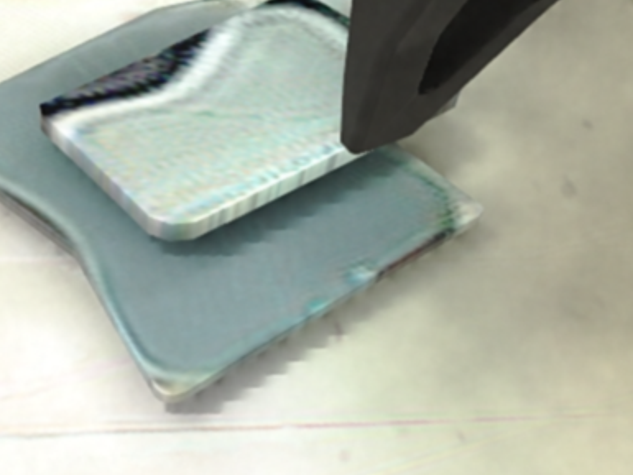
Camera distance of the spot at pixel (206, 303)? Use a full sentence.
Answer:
The spot at pixel (206, 303) is at a depth of 219 mm.
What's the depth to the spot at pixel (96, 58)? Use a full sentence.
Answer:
The distance between the camera and the spot at pixel (96, 58) comes out to 246 mm.
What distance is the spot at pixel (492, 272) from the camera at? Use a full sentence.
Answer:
The image puts the spot at pixel (492, 272) at a depth of 242 mm.
